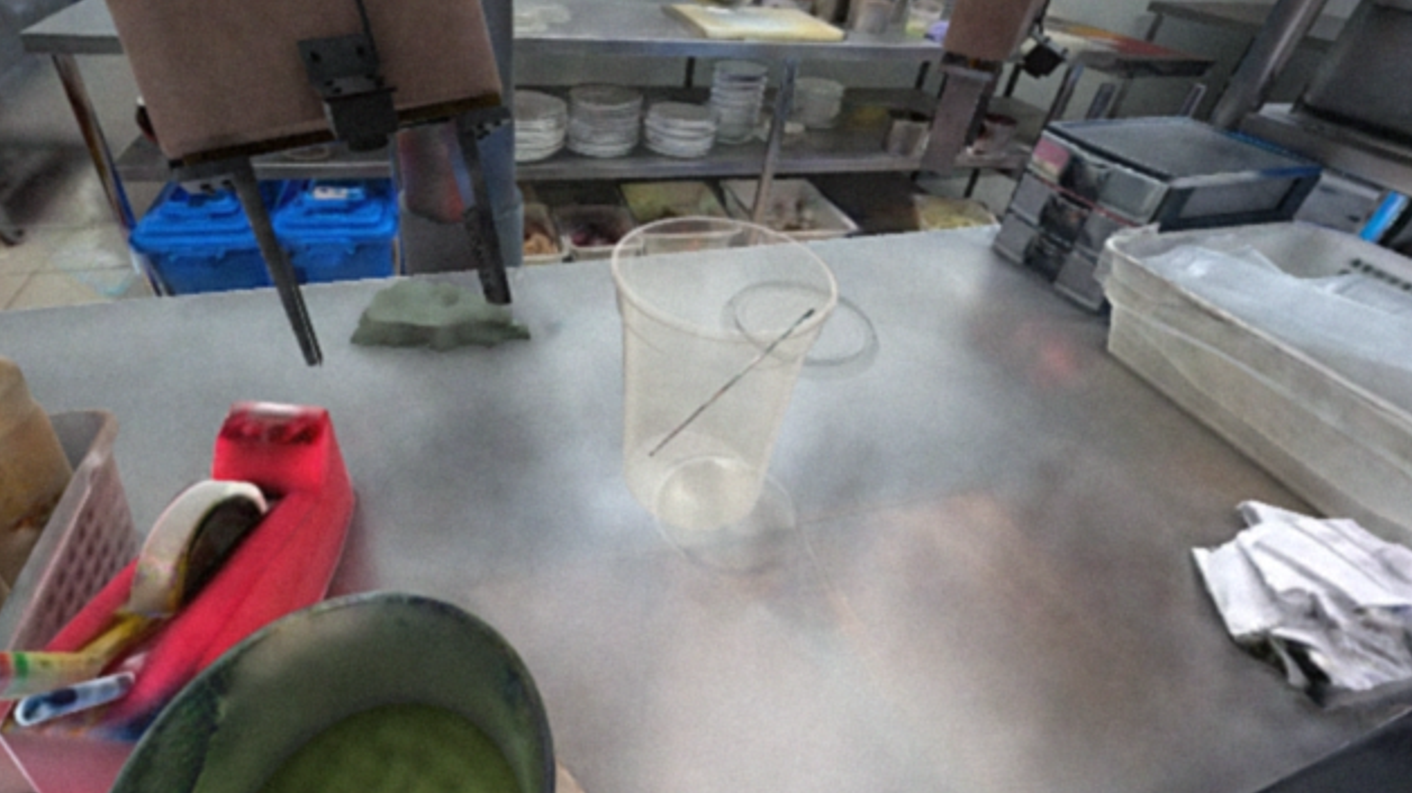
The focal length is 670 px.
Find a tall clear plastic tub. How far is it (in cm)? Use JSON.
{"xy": [720, 299], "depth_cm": 49.4}
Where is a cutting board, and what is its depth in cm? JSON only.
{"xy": [794, 19], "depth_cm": 189.5}
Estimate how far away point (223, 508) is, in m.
0.343
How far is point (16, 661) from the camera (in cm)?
23.8
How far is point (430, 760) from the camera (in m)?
0.321
